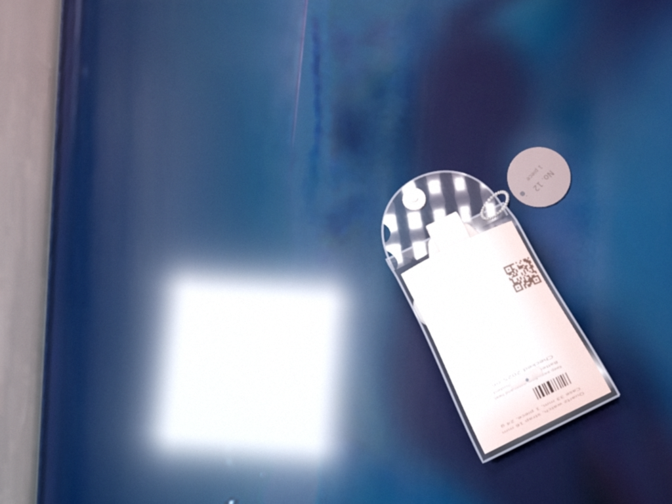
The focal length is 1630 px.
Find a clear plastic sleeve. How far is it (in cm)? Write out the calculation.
Location: (487, 285)
Opposite edges: (423, 174), (551, 429)
Apparent size = sqrt((551 - 423)**2 + (429 - 174)**2) = 285 px
True size ~ 13.8 cm
Depth = focal length * true size / apparent size = 1630 * 13.8 / 285 = 78.9 cm
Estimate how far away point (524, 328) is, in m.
0.746
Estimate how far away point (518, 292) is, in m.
0.751
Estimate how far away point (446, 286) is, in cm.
75.4
